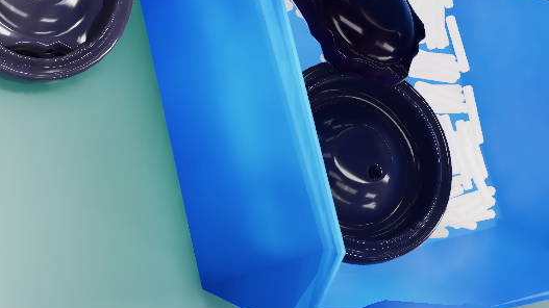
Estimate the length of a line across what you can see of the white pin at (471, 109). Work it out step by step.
True size ≈ 1.9 cm
Endpoints: (466, 85), (479, 143)
Size in pixels = √((479 - 466)² + (143 - 85)²) = 59 px
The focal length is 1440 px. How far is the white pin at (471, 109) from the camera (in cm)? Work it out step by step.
Depth = focal length × true size / size in pixels = 1440 × 1.9 / 59 = 46.4 cm
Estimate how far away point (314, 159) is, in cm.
35.9
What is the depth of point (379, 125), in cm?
43.6
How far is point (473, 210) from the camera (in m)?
0.457
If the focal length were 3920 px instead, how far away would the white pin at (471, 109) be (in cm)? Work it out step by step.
Depth = focal length × true size / size in pixels = 3920 × 1.9 / 59 = 126.2 cm
